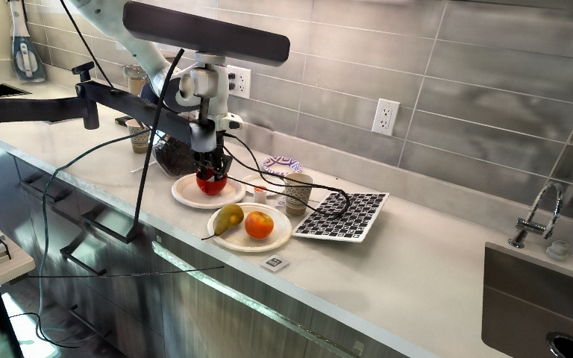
> Tell me the distance between the camera and the checkered calibration board located at (362, 211).
94.9 cm.
> The green fruit located at (230, 219) to the spot at (56, 126), how far?
103.6 cm.
> Compute the depth of the round fruit located at (258, 219) in camera coordinates.
83.0 cm.
> I want to know how far the green fruit located at (230, 219) is from the camera.
86.0 cm.
> Of the spot at (269, 61) and the spot at (386, 84), which one is farther from the camera?
The spot at (386, 84).
> What's the depth of the spot at (268, 282) in this frame?
78.1 cm.
